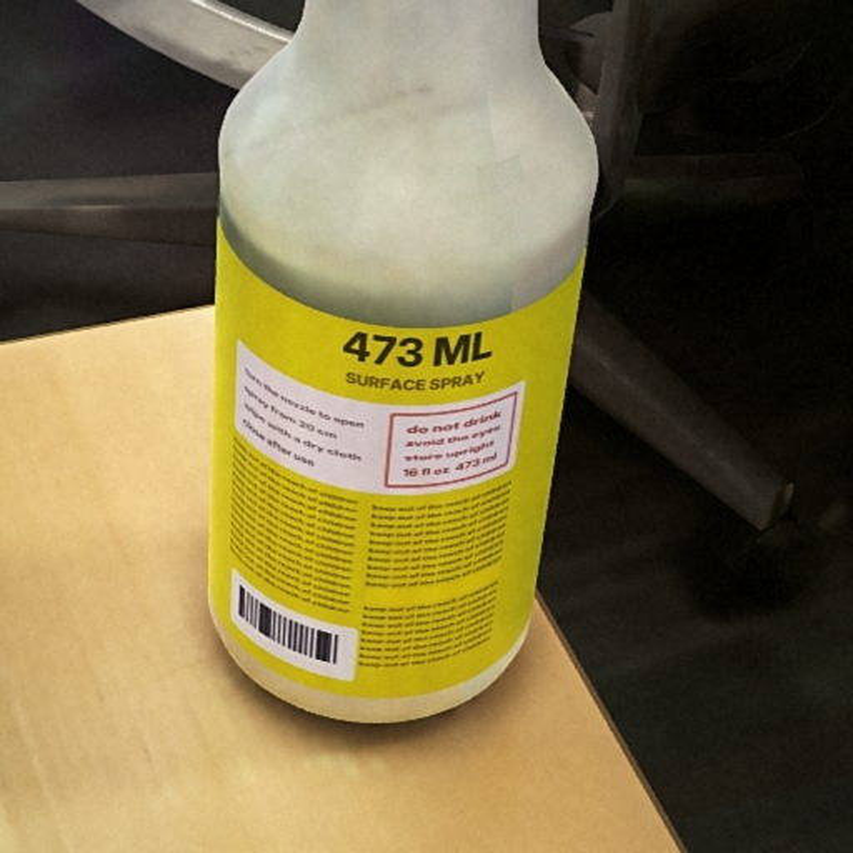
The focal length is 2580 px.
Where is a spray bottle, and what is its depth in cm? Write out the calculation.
Position in the image: (450, 384)
Edge pixels: (213, 355), (569, 364)
Size in the image = sqrt((569 - 213)**2 + (364 - 355)**2) = 356 px
Actual size ~ 6.6 cm
Distance = focal length * actual size / size in the image = 2580 * 6.6 / 356 = 47.8 cm
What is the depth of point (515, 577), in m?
0.506
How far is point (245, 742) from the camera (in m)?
0.515
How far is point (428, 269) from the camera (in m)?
0.438
